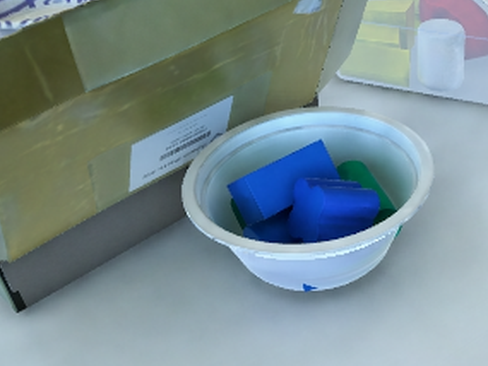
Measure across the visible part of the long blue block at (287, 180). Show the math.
True size ≈ 6.7 cm
Edge pixels: (236, 206), (331, 159)
Size in the image = √((331 - 236)² + (206 - 159)²) = 106 px
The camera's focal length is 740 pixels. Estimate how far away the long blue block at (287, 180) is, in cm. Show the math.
Distance = focal length × true size / size in the image = 740 × 6.7 / 106 = 46.8 cm
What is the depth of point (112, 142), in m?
0.411
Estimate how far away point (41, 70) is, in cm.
34.1
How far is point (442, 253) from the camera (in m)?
0.477
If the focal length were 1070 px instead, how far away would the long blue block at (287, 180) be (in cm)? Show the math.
Distance = focal length × true size / size in the image = 1070 × 6.7 / 106 = 67.6 cm
